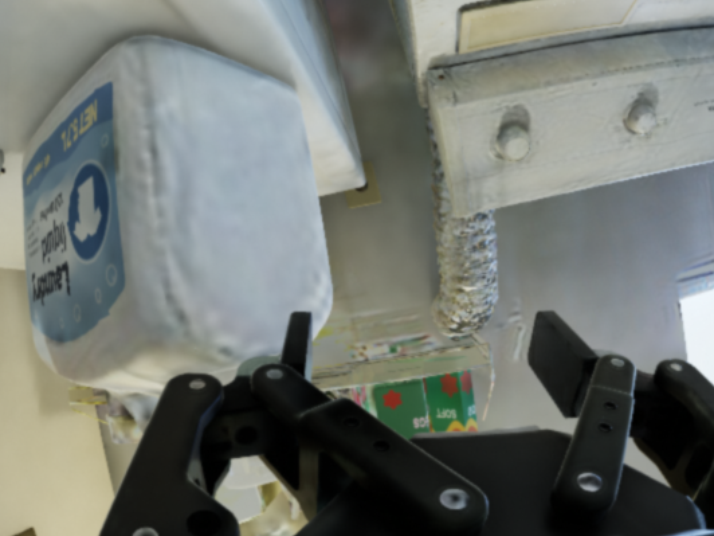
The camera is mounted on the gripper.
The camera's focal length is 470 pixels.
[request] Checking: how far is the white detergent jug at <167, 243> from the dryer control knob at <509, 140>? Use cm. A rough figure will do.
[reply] approx. 42 centimetres
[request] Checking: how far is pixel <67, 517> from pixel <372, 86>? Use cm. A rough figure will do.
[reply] approx. 118 centimetres
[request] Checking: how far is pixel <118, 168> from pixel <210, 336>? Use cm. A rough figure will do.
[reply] approx. 10 centimetres
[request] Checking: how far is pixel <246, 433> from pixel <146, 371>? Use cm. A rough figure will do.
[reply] approx. 14 centimetres
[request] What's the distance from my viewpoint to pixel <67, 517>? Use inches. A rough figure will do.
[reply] approx. 32 inches
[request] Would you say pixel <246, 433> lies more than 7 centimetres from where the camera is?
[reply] yep
